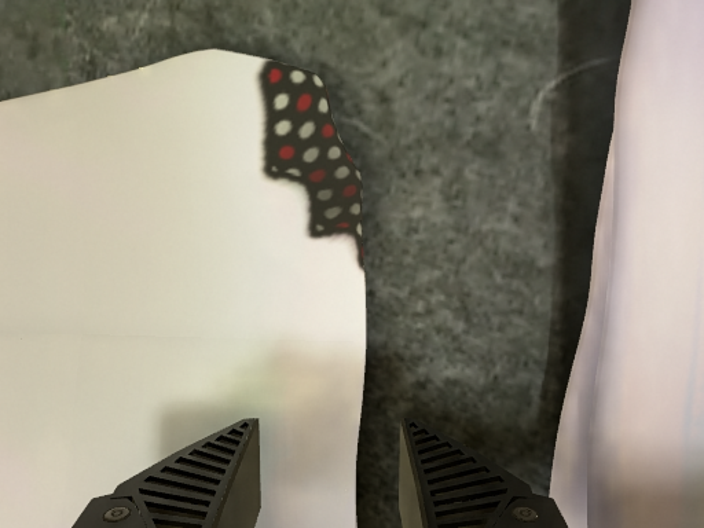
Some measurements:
**Question:** What depth does the camera see point (x=125, y=248) at? (Unit: metres)
**Answer:** The depth of point (x=125, y=248) is 0.201m.

**Question:** What's the depth of point (x=656, y=123) in this frame? (Unit: metres)
**Answer:** Relative to the camera, point (x=656, y=123) sits at a depth of 0.123m.

**Question:** Depth estimate for point (x=118, y=462), please. (Unit: metres)
**Answer:** In this image, the depth of point (x=118, y=462) is roughly 0.196m.

**Question:** Along the viewing direction, how far away is point (x=50, y=508)? (Unit: metres)
**Answer:** Looking through the camera, point (x=50, y=508) is about 0.199m away.

**Question:** the depth at point (x=47, y=327)? (Unit: metres)
**Answer:** Point (x=47, y=327) is at a depth of 0.209m.

**Question:** Can you estimate how far point (x=118, y=462) is from point (x=47, y=327)? (Unit: metres)
**Answer:** As the crow flies, point (x=47, y=327) to point (x=118, y=462) is 0.054m.

